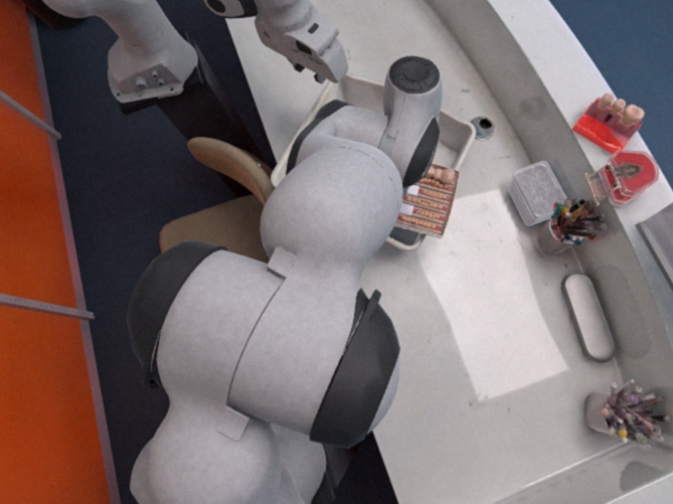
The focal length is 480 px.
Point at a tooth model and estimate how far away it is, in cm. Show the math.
Position in the image: (607, 115)
Opposite edges: (587, 107), (633, 135)
Size in the image = √((633 - 587)² + (135 - 107)²) = 54 px
Actual size ≈ 8.6 cm
Depth = focal length · actual size / size in the image = 480 · 8.6 / 54 = 76.4 cm
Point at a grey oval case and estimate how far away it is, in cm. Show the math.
Position in the image: (582, 308)
Opposite edges: (573, 272), (604, 363)
Size in the image = √((604 - 573)² + (363 - 272)²) = 96 px
Actual size ≈ 17.5 cm
Depth = focal length · actual size / size in the image = 480 · 17.5 / 96 = 87.5 cm
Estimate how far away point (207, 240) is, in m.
1.397
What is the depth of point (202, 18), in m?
2.194
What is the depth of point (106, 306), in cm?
180.5
